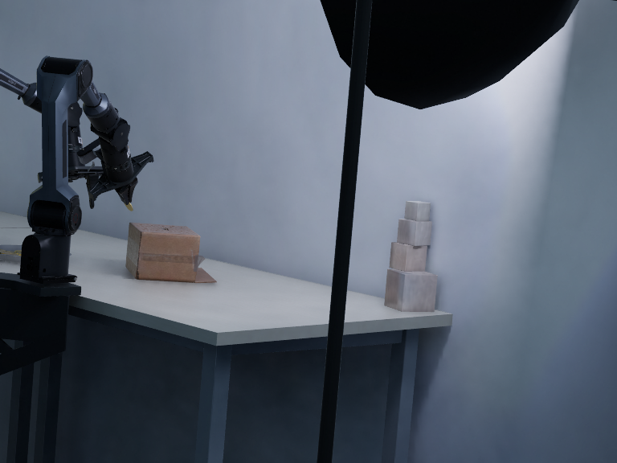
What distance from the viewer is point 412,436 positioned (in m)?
4.31

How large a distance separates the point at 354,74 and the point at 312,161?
1.49 m

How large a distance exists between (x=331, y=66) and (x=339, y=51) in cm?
93.8

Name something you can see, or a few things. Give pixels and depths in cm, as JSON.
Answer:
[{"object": "brown cardboard box", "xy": [169, 255], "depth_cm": 433.7}, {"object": "wooden cube", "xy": [398, 287], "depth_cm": 420.9}]

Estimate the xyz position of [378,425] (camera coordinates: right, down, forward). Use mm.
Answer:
(154, 425, 4388)

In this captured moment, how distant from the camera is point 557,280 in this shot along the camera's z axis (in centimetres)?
401.6

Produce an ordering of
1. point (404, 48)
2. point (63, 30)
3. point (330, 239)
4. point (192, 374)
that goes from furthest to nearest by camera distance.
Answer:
1. point (63, 30)
2. point (192, 374)
3. point (330, 239)
4. point (404, 48)

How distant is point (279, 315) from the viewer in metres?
4.00

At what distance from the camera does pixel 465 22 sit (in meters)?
3.46

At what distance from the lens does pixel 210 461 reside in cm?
386.3

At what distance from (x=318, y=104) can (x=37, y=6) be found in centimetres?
111.7

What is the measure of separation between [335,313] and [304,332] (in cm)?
81.6

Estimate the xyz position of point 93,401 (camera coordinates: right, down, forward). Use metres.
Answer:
(-0.551, 0.436, 5.137)

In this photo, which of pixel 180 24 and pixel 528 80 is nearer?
pixel 528 80

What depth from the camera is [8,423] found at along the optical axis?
5.42 metres

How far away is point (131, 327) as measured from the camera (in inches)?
159.19

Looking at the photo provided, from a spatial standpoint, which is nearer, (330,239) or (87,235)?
(330,239)

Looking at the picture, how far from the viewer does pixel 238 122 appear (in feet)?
15.46
